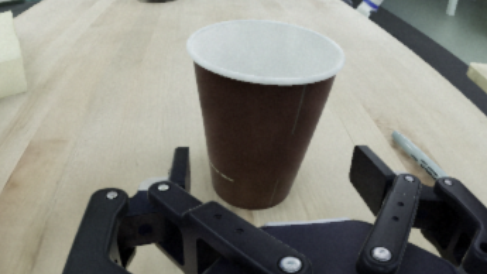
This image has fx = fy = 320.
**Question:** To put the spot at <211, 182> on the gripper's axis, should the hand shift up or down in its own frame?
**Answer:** down

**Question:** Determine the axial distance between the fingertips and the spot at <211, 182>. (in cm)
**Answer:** 4.8

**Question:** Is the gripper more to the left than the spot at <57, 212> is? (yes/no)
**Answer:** no

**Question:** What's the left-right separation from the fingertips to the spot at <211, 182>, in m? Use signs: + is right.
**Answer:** -0.033

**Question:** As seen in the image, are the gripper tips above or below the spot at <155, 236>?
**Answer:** above

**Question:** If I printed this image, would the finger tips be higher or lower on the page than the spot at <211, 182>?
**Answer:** higher

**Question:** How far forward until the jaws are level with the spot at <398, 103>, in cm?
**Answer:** 16.1

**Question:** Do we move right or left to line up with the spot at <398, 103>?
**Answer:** right

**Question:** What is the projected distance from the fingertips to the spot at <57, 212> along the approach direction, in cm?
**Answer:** 1.3

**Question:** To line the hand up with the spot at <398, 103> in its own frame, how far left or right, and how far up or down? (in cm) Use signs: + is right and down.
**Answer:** [18.6, 2.0]

